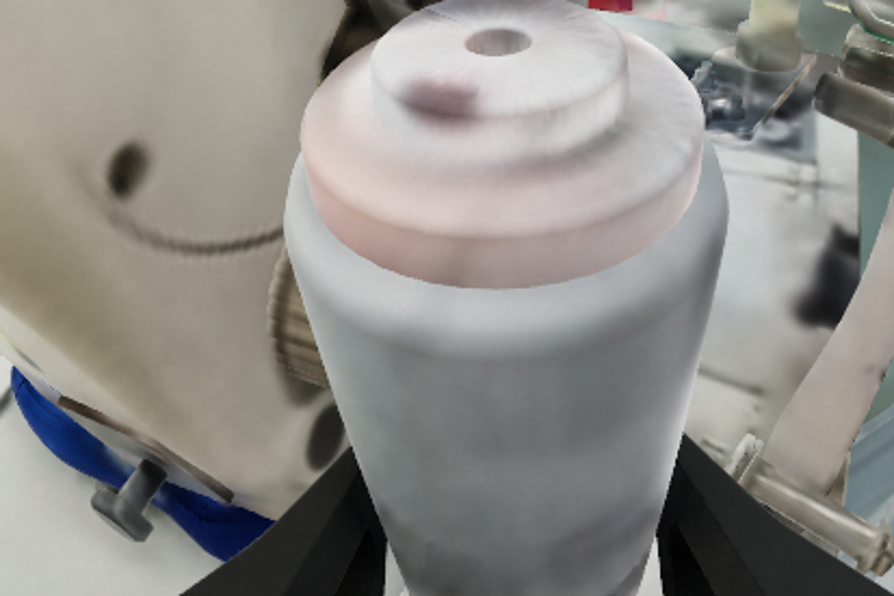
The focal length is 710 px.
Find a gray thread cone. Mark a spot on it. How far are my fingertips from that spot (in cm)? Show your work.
Where the fingertips would meet: pixel (518, 462), depth ≈ 11.0 cm
Gray thread cone: pixel (592, 230), depth ≈ 4.8 cm
Forward = object depth − fingertip depth = 4.8 − 11.0 = -6.2 cm
Right of the fingertips ≈ 0.4 cm
Down from the fingertips ≈ -3.4 cm
Total distance = √(forward² + right² + down²) = √((-6.2)² + 0.4² + (-3.4)²) = 7.1 cm
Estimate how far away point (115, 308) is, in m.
0.104
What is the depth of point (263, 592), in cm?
6.3
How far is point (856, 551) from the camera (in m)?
0.170
